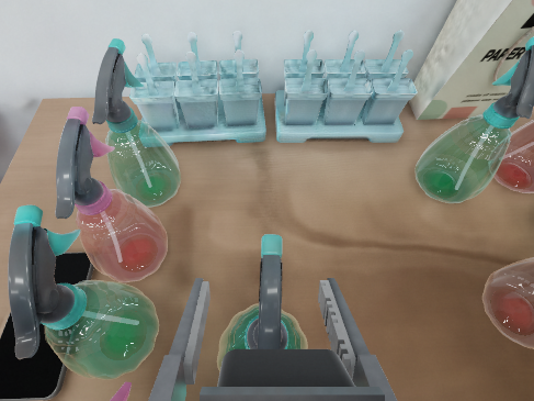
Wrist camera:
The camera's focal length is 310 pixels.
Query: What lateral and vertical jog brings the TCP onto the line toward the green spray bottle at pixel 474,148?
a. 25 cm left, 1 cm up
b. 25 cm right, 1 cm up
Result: b. 25 cm right, 1 cm up
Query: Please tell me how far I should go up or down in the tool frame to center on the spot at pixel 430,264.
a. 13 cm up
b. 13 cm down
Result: b. 13 cm down
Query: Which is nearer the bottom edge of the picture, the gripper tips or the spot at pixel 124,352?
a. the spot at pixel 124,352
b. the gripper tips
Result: a. the spot at pixel 124,352
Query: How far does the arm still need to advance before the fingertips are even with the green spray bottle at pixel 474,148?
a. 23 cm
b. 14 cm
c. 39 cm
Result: a. 23 cm
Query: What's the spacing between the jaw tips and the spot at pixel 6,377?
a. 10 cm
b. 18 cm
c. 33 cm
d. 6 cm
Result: c. 33 cm
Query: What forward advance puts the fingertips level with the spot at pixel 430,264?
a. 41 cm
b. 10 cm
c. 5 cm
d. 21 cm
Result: d. 21 cm
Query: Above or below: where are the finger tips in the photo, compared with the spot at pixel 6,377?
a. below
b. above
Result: b. above
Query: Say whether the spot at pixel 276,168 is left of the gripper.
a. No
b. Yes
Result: a. No
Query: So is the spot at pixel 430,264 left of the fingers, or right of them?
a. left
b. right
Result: b. right
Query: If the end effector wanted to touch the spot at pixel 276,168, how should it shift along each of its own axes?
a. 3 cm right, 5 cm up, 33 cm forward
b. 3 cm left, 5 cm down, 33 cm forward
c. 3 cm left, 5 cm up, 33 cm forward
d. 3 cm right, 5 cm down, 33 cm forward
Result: d. 3 cm right, 5 cm down, 33 cm forward
